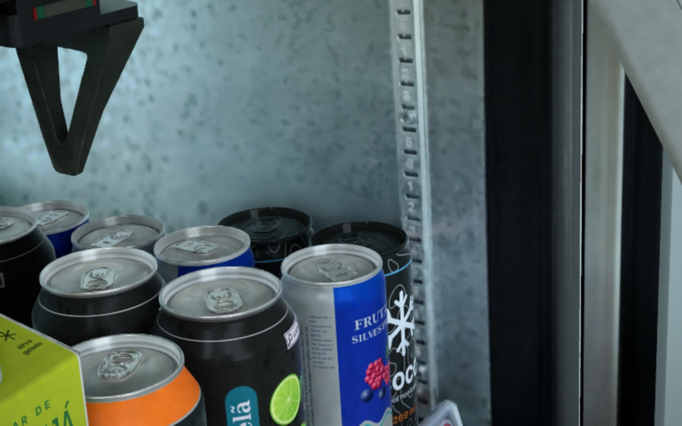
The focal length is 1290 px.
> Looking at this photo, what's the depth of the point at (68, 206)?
75.2 cm
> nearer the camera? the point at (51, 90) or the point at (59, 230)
The point at (51, 90)
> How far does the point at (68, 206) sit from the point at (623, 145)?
32.0 cm
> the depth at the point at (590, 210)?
66.6 cm
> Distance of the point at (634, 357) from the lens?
68.3 cm
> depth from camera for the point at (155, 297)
58.9 cm
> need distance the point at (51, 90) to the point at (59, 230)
14.3 cm
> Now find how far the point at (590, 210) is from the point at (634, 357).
8.4 cm
